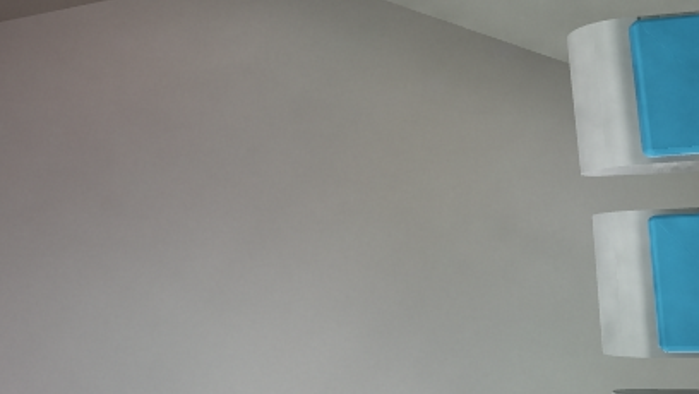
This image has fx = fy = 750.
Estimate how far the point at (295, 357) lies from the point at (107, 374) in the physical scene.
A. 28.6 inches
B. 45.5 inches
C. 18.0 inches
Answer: C
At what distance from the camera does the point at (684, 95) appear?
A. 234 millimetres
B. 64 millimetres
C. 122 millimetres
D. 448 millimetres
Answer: C
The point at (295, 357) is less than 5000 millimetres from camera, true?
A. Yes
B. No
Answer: A
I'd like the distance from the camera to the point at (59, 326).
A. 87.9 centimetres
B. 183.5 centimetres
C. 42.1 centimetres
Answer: B
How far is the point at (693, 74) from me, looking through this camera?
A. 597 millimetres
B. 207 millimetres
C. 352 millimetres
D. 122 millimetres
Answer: D
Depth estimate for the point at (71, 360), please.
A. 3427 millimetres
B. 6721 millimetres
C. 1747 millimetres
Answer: C
